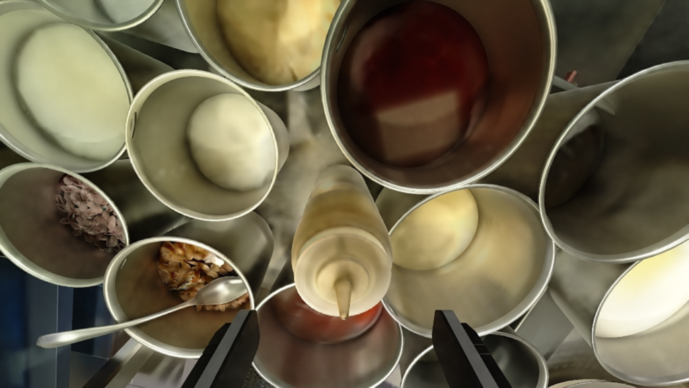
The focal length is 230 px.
Query: Work out whether the spoon near (225, 287) or the spot at pixel (18, 348) is the more distant one. Tell me briefly.
Result: the spot at pixel (18, 348)
Query: Based on this photo, what's the distance between the spot at pixel (327, 23) and the spoon near (225, 287)? Answer in a sentence.
Result: I'd say 11.6 inches.
Query: What's the distance between the spot at pixel (644, 269) and the spot at pixel (438, 236)? Answer in a sentence.
Result: The distance is about 8.9 inches.
Query: What depth does the camera see the spot at pixel (438, 236) at? Tell me briefly.
Result: About 12.0 inches from the camera.
Query: Checking: how far is the spot at pixel (438, 43) from my camera right now? Tell me briefly.
Result: About 8.0 inches.
Query: Need depth of the spot at pixel (327, 23) from the camera. Tell me briefly.
Result: Looks like 8.0 inches.
Query: What's the as-the-crow-flies distance from the spot at pixel (18, 348) to the spot at pixel (305, 33)? Tell me briefly.
Result: Close to 34.3 inches.
Query: What's the camera depth reading for the spot at pixel (644, 269)? Answer in a sentence.
Result: I'd estimate 10.4 inches.
